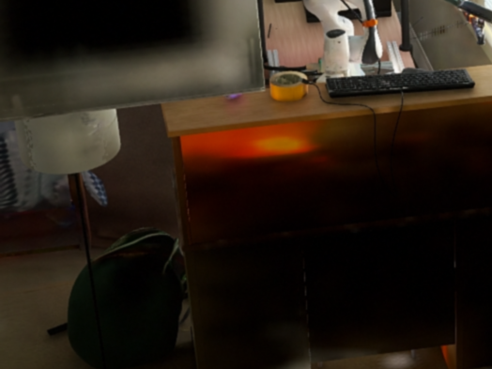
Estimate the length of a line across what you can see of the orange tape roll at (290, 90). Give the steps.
Actual size ≈ 11.7 cm
Opposite edges: (269, 86), (307, 86)
Size in the image = 307 - 269 = 38 px
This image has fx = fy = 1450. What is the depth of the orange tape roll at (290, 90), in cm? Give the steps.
Depth = focal length · actual size / size in the image = 1450 · 11.7 / 38 = 446.4 cm
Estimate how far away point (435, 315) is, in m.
4.82
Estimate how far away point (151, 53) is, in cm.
415.2
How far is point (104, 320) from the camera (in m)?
5.04
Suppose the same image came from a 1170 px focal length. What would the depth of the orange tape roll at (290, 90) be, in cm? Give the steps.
Depth = focal length · actual size / size in the image = 1170 · 11.7 / 38 = 360.2 cm
